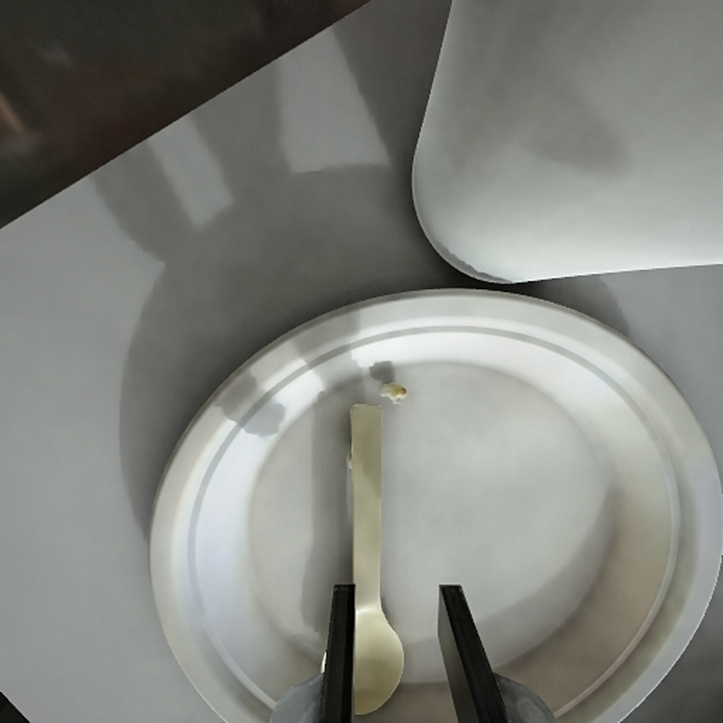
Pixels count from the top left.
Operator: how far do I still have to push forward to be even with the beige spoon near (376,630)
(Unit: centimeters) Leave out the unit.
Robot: 2.4
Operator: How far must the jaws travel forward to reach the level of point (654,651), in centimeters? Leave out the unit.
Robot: 1.3
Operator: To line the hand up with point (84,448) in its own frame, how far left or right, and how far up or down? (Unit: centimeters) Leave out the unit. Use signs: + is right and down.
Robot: -12.9, -4.6
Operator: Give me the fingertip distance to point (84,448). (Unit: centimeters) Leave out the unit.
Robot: 14.0
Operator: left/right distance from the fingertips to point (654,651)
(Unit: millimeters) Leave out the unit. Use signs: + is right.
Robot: +110
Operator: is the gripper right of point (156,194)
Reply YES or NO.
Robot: YES
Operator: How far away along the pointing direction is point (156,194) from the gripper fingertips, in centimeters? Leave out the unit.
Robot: 2.8
